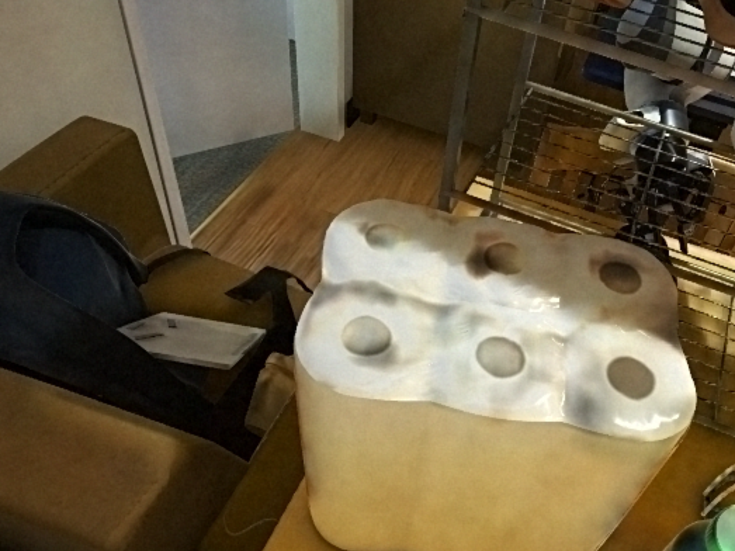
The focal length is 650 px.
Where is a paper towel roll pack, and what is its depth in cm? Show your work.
Position in the image: (460, 329)
Endpoints: (293, 361), (688, 430)
Apparent span = √((688 − 293)² + (430 − 361)²) = 401 px
Physical span ≈ 29.4 cm
Depth = focal length × physical span ÷ apparent span = 650 × 29.4 ÷ 401 = 47.7 cm
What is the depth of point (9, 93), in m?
1.083
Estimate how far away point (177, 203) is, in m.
1.615
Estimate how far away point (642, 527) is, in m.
0.754
